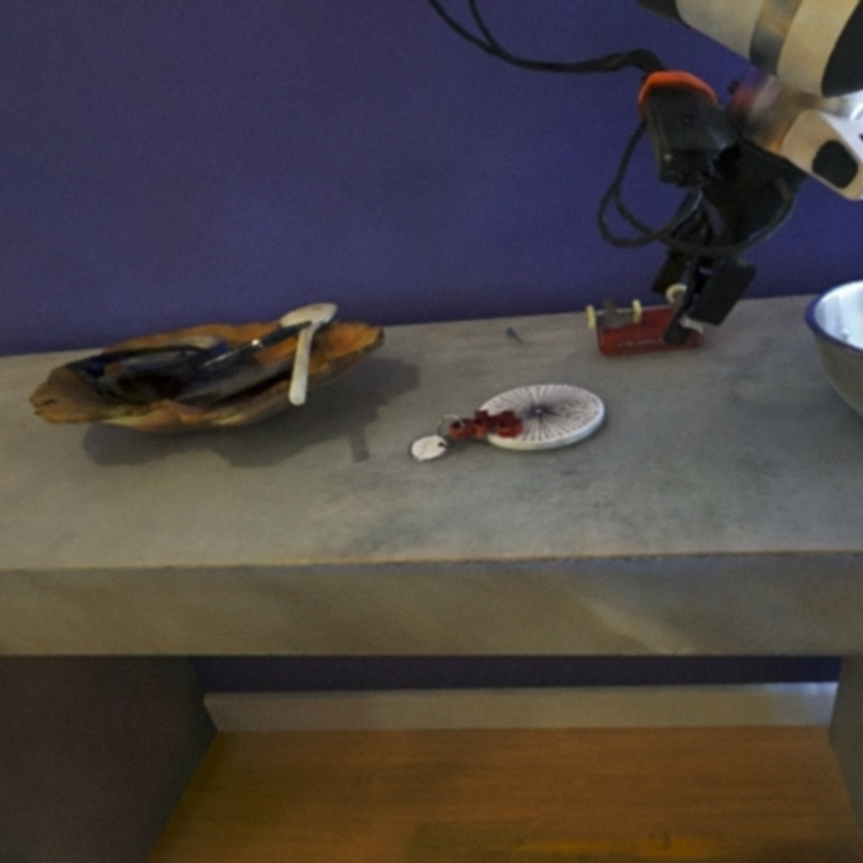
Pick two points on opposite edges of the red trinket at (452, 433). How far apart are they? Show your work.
Actual size ≈ 8.6 cm
Opposite edges: (408, 446), (515, 416)
Size in pixels = √((515 − 408)² + (446 − 416)²) = 111 px
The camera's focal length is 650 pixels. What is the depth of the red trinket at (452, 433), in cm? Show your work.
Distance from the camera = focal length × actual size / size in pixels = 650 × 8.6 / 111 = 50.4 cm
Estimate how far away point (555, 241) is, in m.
0.74
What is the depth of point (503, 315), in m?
0.79
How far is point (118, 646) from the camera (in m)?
0.47
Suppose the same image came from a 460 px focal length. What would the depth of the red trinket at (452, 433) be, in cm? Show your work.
Distance from the camera = focal length × actual size / size in pixels = 460 × 8.6 / 111 = 35.6 cm
